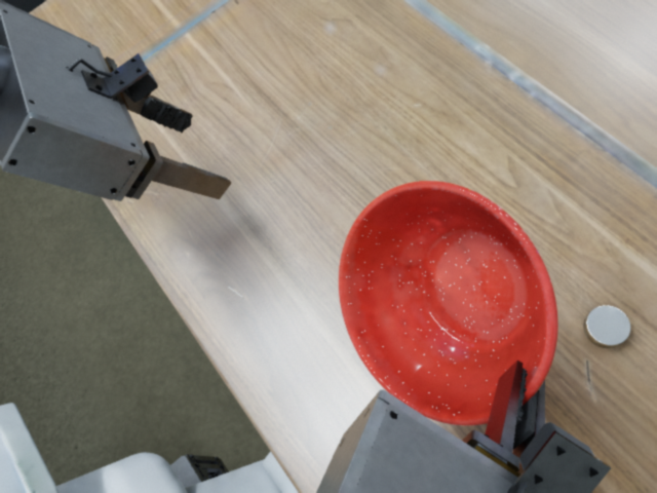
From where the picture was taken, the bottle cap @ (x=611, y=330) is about 52.2 centimetres away.
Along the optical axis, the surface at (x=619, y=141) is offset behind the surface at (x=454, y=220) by 21.1 centimetres.
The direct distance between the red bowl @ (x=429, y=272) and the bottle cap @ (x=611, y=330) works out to 21.7 centimetres.
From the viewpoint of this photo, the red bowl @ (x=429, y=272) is 42.2 centimetres away.
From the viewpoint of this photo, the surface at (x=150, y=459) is 78.8 centimetres away.
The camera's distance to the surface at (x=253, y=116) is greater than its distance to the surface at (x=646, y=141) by 11.1 centimetres.
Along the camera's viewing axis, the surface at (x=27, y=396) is 158.7 centimetres out.
